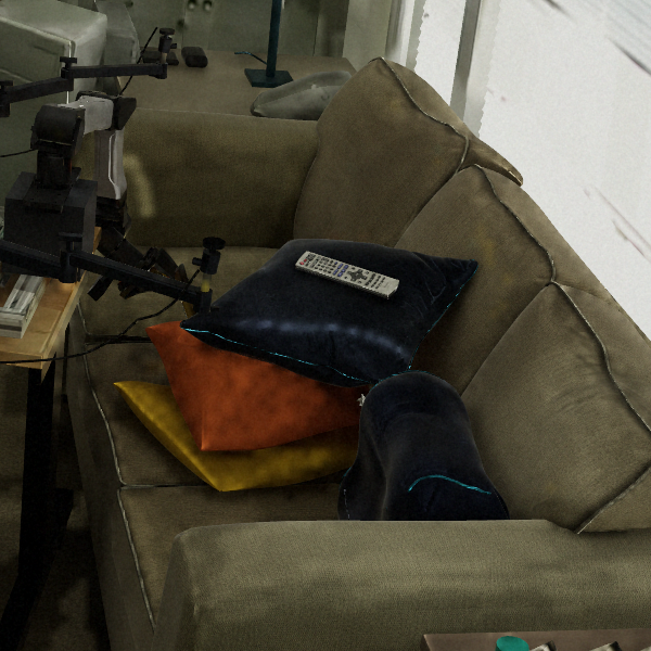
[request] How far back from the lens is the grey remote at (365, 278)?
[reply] About 3.19 m.
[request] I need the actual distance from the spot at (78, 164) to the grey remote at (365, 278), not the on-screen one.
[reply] About 1.08 m.
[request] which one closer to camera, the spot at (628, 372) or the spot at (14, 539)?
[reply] The spot at (628, 372).
